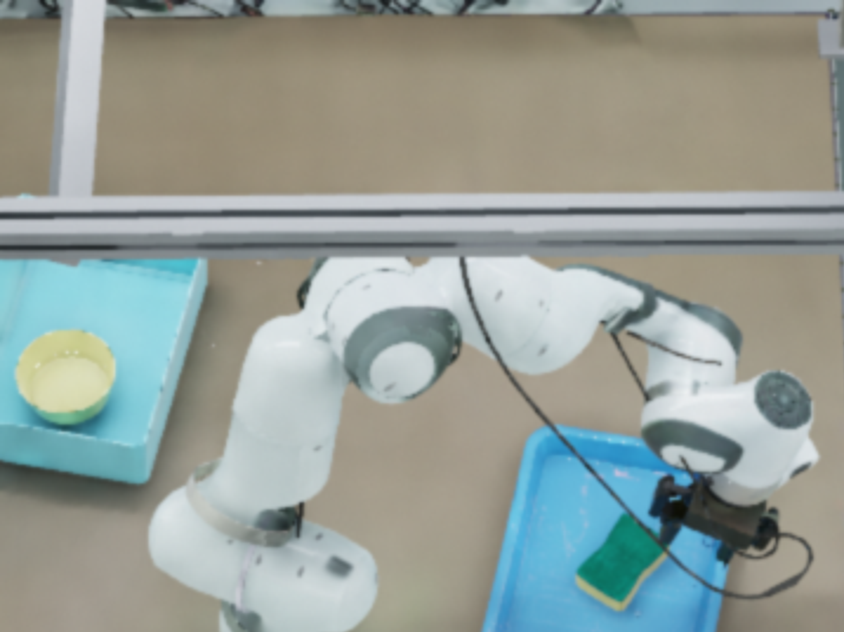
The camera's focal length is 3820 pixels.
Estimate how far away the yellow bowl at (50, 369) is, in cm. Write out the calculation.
True size ≈ 11.4 cm
Opposite edges: (17, 377), (112, 377)
Size in the image = 112 − 17 = 95 px
Depth = focal length × true size / size in the image = 3820 × 11.4 / 95 = 458.4 cm
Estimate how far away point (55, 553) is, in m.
4.505
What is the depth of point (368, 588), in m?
4.056
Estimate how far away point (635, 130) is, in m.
4.828
